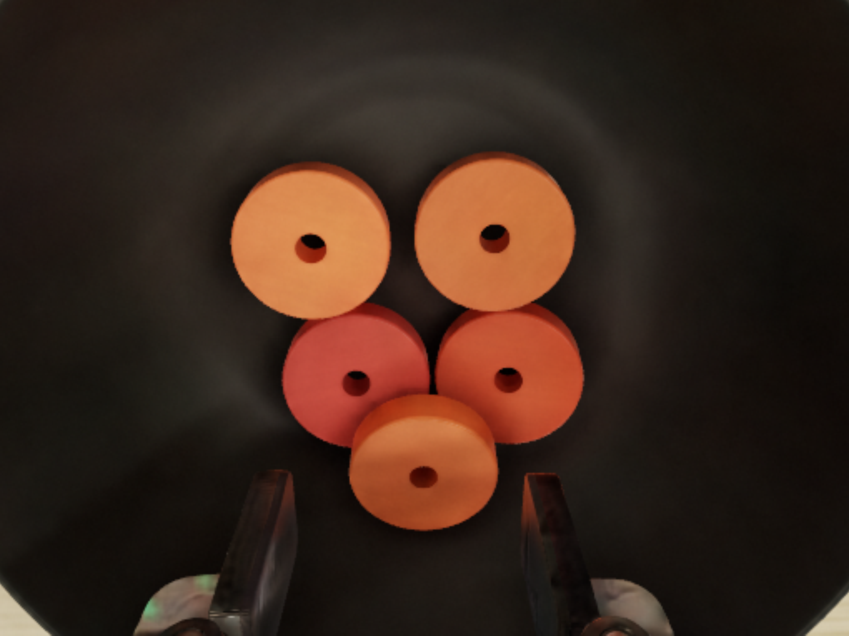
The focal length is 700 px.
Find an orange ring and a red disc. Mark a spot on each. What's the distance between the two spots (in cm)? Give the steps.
Orange ring: at (415, 447), depth ≈ 16.5 cm
Red disc: at (553, 360), depth ≈ 16.7 cm
Offset across the image ≈ 3.9 cm
Depth offset = 16.7 - 16.5 = 0.2 cm
Distance = √(offset across the image² + depth offset²) = √(3.9² + 0.2²) = 3.9 cm
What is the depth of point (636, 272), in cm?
17.0
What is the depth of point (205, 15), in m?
0.130
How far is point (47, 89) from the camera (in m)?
0.116
